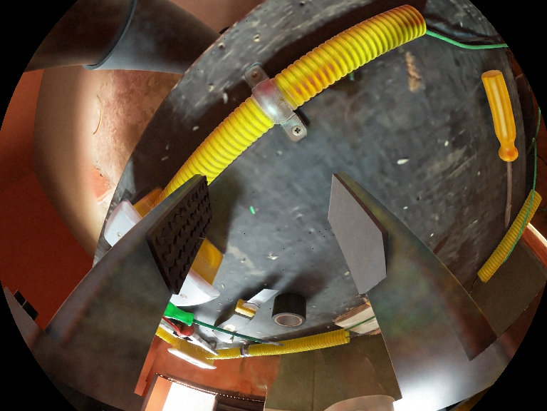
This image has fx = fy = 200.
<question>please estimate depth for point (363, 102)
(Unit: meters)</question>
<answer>The depth is 0.110 meters.</answer>
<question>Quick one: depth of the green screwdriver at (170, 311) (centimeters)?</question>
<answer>Its depth is about 22.6 centimeters.</answer>
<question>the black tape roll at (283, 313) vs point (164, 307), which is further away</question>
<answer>Looks like the black tape roll at (283, 313).</answer>
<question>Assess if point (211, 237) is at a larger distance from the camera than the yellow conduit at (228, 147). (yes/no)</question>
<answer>Yes</answer>
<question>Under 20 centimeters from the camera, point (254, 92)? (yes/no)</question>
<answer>Yes</answer>
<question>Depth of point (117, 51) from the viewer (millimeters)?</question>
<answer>163 millimeters, roughly.</answer>
